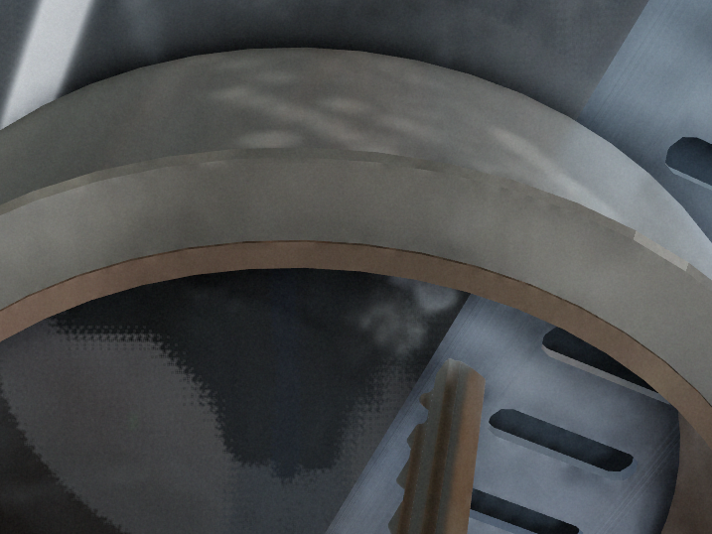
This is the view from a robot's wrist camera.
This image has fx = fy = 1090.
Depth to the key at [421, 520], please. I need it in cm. ~8.0 cm.
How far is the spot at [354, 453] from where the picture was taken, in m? ~0.112 m.
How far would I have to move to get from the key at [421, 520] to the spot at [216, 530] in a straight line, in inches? ~1.7 in.
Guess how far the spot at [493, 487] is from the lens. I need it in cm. ~11.8 cm.
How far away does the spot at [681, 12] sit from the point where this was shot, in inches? ~3.7 in.
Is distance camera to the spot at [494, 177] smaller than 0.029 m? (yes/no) No.
